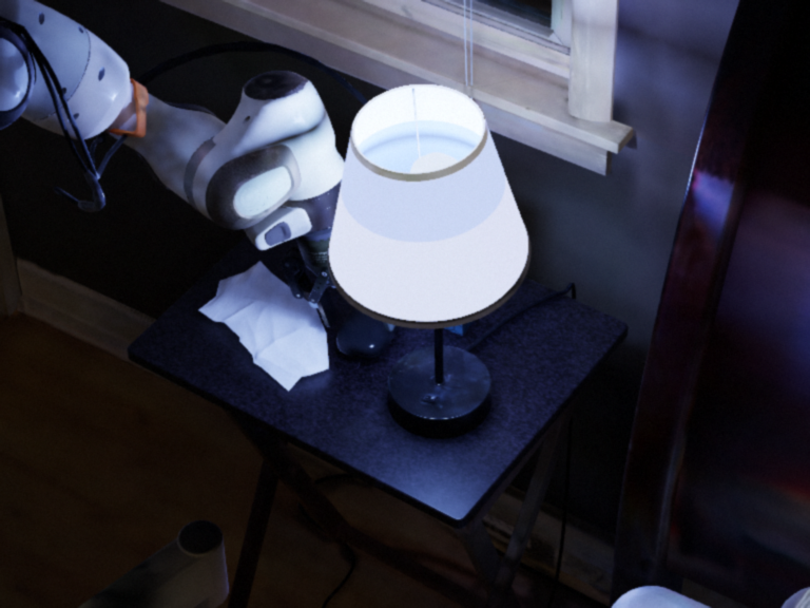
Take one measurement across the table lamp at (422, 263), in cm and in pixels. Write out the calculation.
Real span: about 20.7 cm
Endpoints: (341, 294), (525, 225)
Span in pixels = sqrt((525 - 341)^2 + (294 - 225)^2) = 197 px
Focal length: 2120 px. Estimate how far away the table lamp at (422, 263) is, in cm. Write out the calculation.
Distance = focal length * real span / span in pixels = 2120 * 20.7 / 197 = 222.8 cm
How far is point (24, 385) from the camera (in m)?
3.390
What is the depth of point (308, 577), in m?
3.103
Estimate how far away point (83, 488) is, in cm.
323.5
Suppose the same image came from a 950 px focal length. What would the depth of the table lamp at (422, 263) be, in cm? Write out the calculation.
Distance = focal length * real span / span in pixels = 950 * 20.7 / 197 = 99.8 cm
